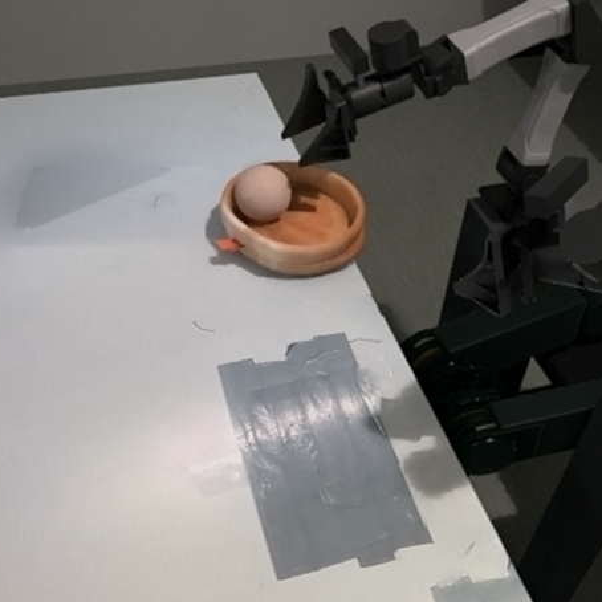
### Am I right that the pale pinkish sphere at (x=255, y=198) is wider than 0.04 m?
Yes.

